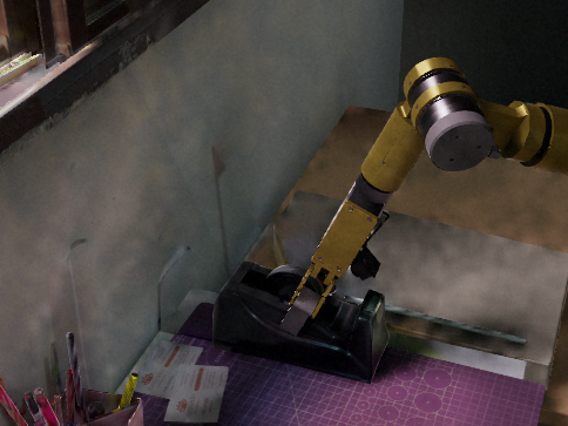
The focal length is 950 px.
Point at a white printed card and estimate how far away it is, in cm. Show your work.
Pixel: (202, 401)
Endpoints: (172, 389), (221, 399)
Size in the image = sqrt((221 - 172)^2 + (399 - 389)^2) = 50 px
Actual size: about 6.0 cm
Depth = focal length * actual size / size in the image = 950 * 6.0 / 50 = 114.0 cm
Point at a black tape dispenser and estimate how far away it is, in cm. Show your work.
Pixel: (360, 339)
Endpoints: (217, 298), (389, 338)
Size in the image = sqrt((389 - 217)^2 + (338 - 298)^2) = 177 px
Actual size: about 21.3 cm
Depth = focal length * actual size / size in the image = 950 * 21.3 / 177 = 114.3 cm
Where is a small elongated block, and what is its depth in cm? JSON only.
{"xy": [8, 73], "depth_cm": 94.8}
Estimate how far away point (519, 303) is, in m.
1.293
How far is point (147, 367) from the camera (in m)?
1.128
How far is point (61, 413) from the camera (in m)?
0.914
